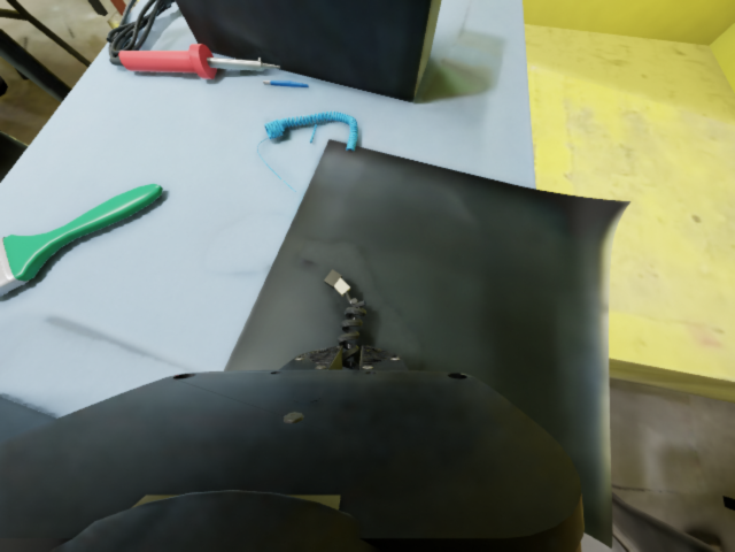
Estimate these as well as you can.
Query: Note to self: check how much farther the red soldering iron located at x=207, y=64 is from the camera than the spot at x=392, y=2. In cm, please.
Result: 7.6 centimeters
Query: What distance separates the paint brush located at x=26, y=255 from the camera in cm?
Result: 22.1 centimeters
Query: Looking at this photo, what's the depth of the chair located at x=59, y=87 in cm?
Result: 42.4 centimeters
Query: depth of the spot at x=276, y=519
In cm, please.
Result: 1.8 centimeters
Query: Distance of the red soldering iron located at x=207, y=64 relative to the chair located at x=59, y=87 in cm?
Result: 36.9 centimeters
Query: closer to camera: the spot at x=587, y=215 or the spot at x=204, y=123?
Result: The spot at x=587, y=215
